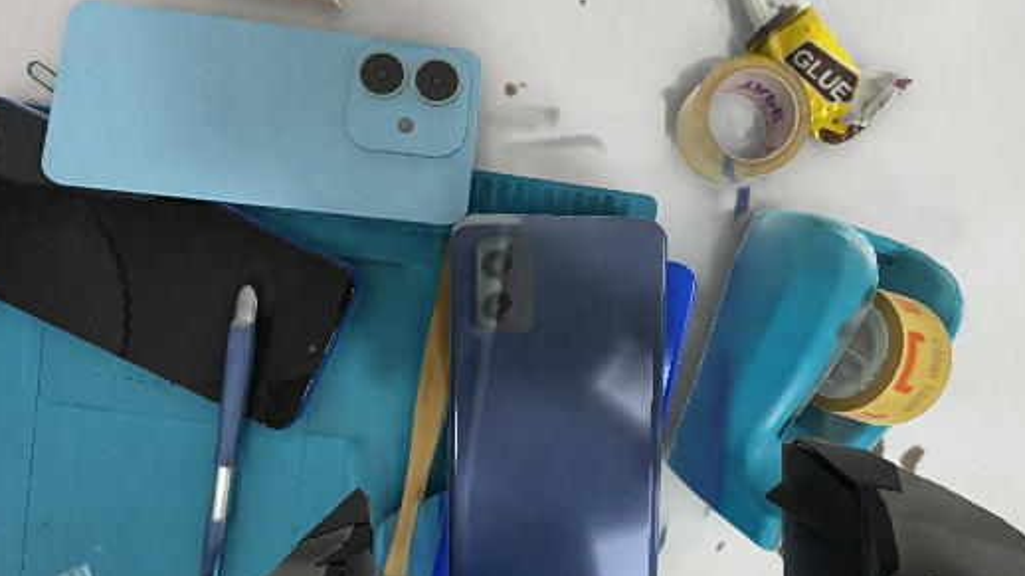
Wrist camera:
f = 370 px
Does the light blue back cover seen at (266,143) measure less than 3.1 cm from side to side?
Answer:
No.
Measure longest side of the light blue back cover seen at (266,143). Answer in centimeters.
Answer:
Best guess, 16.5 cm.
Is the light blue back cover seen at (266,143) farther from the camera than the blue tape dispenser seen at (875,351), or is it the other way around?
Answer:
That's the light blue back cover.
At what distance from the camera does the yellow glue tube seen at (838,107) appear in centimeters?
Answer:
Estimated at 15.0 cm.
